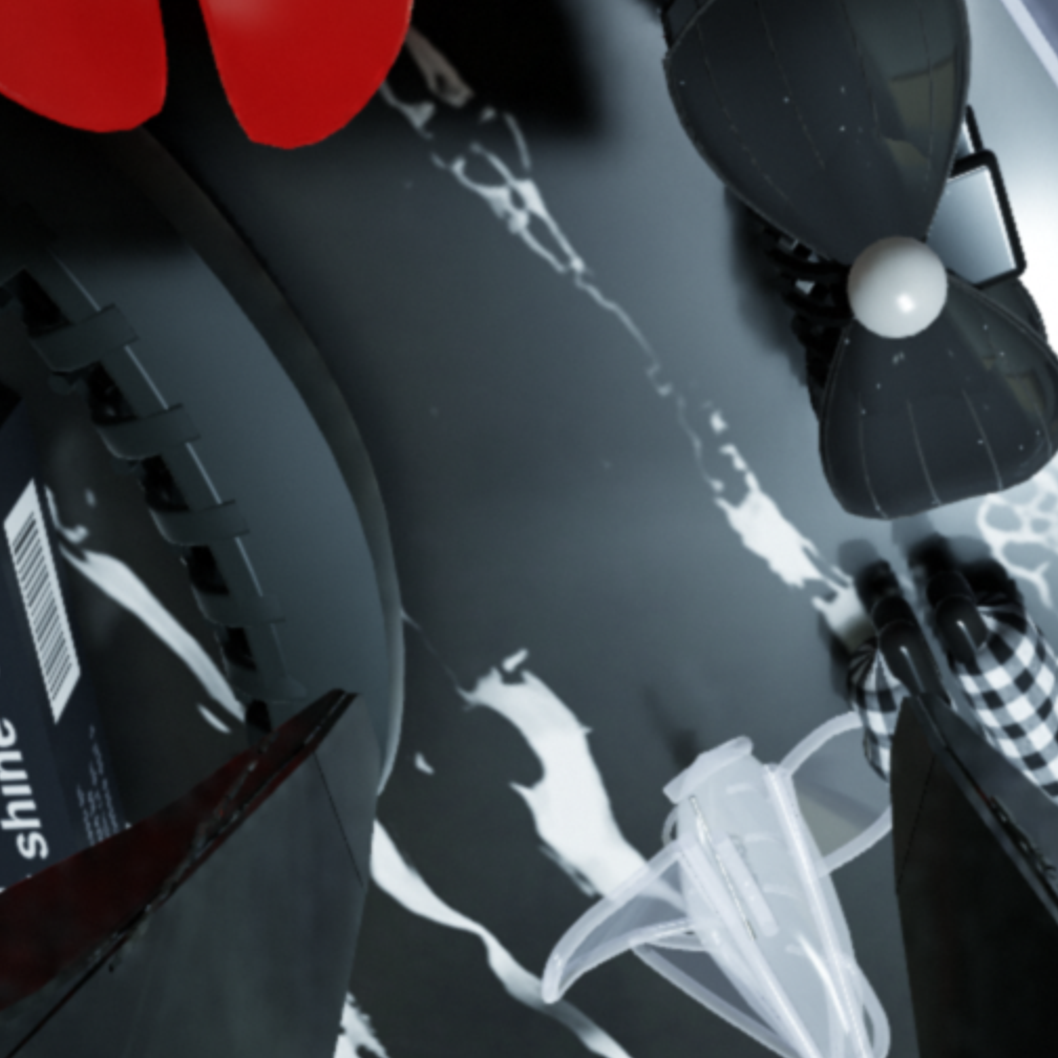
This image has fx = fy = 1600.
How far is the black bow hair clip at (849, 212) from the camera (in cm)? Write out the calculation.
True size: about 3.0 cm
Opposite edges: (756, 239), (1001, 170)
Size in pixels = sqrt((1001 - 756)^2 + (239 - 170)^2) = 255 px
Depth = focal length * true size / size in pixels = 1600 * 3.0 / 255 = 18.8 cm
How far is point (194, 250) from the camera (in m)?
0.192
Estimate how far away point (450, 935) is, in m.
0.277
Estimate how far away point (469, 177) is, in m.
0.206
